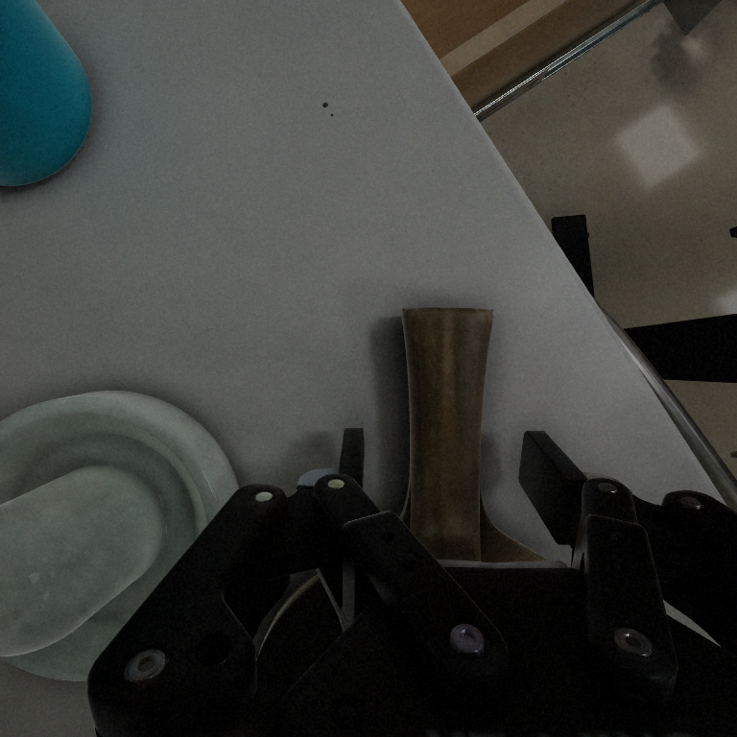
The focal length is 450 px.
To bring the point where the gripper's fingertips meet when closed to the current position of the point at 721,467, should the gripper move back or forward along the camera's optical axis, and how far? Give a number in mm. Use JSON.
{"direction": "forward", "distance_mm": 92}

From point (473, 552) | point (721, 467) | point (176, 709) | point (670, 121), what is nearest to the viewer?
point (176, 709)

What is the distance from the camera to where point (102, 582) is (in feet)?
0.43

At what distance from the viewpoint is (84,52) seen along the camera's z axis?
0.581 feet

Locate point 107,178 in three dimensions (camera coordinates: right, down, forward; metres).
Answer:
(-0.103, -0.075, 0.178)

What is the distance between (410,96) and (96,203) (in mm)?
132

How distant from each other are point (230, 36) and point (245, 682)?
21.3 cm

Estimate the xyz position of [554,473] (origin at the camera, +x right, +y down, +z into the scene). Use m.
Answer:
(0.057, 0.032, 0.138)

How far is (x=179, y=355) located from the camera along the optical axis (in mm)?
179

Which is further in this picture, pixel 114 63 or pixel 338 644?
pixel 114 63

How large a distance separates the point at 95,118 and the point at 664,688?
23.7 centimetres

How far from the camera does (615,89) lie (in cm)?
105.1

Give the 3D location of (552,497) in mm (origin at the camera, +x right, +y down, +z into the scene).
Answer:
(57, 40, 139)

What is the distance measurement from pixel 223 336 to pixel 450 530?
0.372ft

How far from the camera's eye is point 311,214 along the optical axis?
17.9 centimetres

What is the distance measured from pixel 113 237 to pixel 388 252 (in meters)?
0.11

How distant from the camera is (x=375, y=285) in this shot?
0.18 m

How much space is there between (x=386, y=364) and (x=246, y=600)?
4.08 inches

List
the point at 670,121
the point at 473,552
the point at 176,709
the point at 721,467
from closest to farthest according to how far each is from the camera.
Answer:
the point at 176,709, the point at 473,552, the point at 721,467, the point at 670,121

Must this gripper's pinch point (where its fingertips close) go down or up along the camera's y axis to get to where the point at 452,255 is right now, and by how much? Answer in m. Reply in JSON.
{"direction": "up", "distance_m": 0.075}

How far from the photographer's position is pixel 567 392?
7.17 inches

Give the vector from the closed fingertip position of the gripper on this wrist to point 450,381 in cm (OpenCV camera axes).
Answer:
(0.2, -2.6, -1.4)

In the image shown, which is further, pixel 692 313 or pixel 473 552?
pixel 692 313

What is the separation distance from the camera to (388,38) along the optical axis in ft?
0.59

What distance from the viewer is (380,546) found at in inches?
3.49

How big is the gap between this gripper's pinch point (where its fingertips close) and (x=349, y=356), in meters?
0.05

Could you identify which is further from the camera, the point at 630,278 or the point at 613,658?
the point at 630,278
